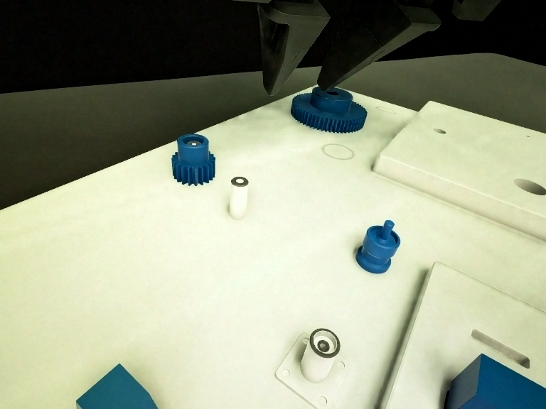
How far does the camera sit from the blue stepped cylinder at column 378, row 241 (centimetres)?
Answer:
12.6
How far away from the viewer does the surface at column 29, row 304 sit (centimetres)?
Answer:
10.1
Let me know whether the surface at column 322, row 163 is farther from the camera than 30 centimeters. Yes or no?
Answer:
No
